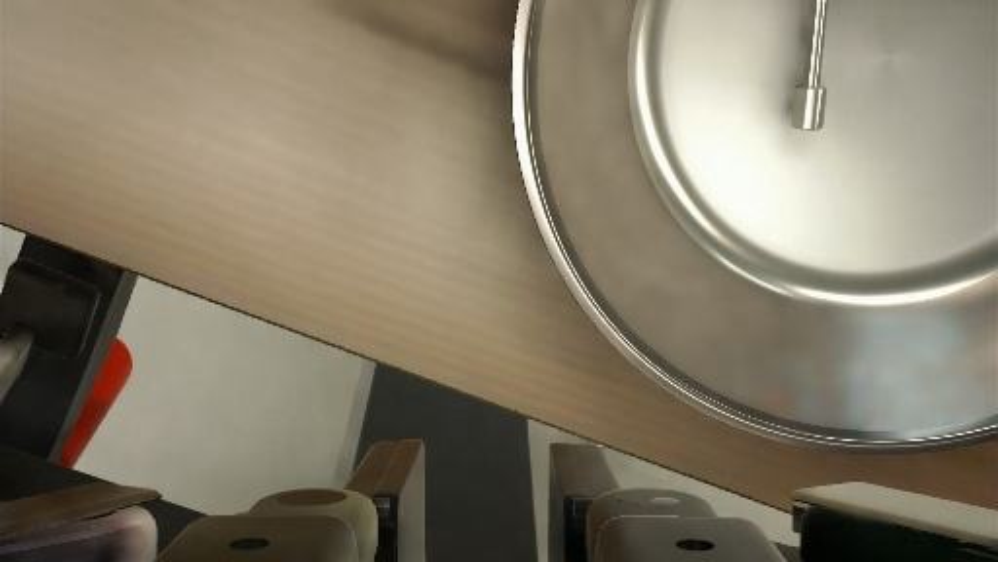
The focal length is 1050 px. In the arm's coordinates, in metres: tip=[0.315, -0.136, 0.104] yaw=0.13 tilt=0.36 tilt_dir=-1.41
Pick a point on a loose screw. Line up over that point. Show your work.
Loose screw: pixel (813, 108)
Where the gripper would land: (485, 319)
Offset right in the image ≈ 0.057 m
Offset up in the image ≈ 0.044 m
Image right, in the arm's axes = (cos(yaw), sin(yaw)) = (cos(0.13), sin(0.13)) = (0.992, 0.130)
Image up, in the arm's axes = (-sin(yaw), cos(yaw)) = (-0.130, 0.992)
Move = offset right × image right + offset up × image up = 0.057 × (0.992, 0.130) + 0.044 × (-0.130, 0.992) = (0.051, 0.051) m
New position = tip + move = (0.315, -0.136) + (0.051, 0.051) = (0.366, -0.085) m
Length of the move = √(0.051² + 0.051²) = 0.072 m
Lined up already (within 0.02 m)? 0.072 ≥ 0.02, so no
